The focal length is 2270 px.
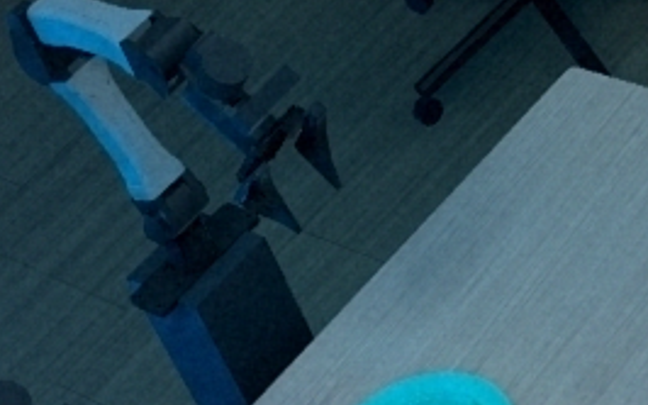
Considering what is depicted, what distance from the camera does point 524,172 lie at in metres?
3.14

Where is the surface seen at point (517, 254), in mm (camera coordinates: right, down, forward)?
(257, 70, 3018)

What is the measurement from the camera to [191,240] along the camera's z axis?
3000mm

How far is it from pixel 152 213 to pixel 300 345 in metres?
0.33

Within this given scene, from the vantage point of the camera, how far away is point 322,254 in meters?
4.22

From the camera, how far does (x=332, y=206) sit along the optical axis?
14.150ft

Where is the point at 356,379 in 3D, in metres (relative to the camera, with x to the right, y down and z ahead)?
(0.043, 0.229, 2.949)

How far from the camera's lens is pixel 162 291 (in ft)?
9.92

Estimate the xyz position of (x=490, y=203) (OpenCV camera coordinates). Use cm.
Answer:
(22.9, 0.2, 311.2)

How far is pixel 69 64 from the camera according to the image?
2.87 meters

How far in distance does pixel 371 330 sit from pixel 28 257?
1.64 metres

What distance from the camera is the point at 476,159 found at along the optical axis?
4.27 metres

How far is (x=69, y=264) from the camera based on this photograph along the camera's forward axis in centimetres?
445.3

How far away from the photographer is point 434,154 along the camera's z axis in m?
4.32

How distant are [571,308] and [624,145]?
307mm

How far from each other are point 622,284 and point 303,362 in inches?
17.14

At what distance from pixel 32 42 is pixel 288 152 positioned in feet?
5.56
